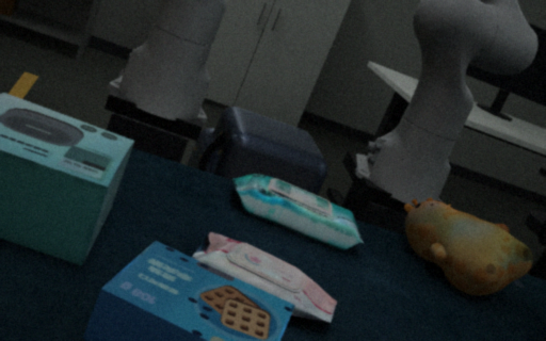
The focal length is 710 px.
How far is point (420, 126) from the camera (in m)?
1.32
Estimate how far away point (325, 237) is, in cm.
103.4
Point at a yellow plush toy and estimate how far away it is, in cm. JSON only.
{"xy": [446, 232], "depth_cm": 109.4}
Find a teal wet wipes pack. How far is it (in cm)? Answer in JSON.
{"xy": [288, 214], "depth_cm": 103.0}
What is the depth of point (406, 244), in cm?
119.2
